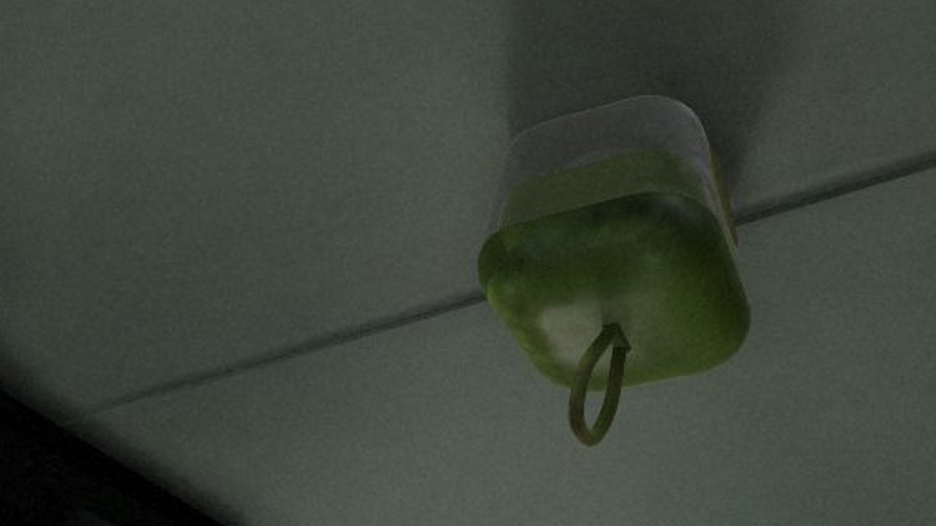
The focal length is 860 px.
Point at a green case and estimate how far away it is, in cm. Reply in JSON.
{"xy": [653, 257], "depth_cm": 14.4}
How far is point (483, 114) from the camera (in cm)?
17.8
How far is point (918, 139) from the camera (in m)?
0.179
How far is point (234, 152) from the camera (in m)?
0.188
